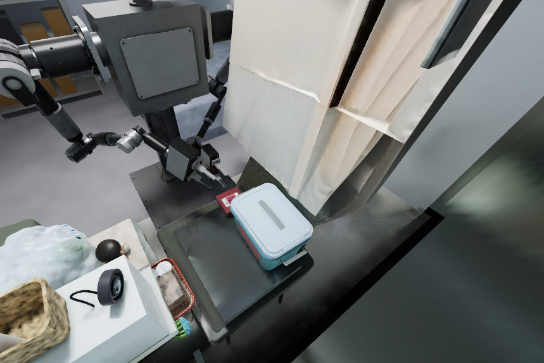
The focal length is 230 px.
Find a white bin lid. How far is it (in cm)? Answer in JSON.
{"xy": [272, 221], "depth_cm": 78.8}
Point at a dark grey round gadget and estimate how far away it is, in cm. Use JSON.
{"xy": [107, 279], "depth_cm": 38.8}
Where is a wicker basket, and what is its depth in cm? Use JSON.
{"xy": [28, 310], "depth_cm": 40.0}
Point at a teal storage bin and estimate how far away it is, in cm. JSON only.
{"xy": [263, 260], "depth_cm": 79.5}
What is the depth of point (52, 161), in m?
2.038
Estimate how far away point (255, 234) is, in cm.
75.6
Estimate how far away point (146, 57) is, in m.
0.699
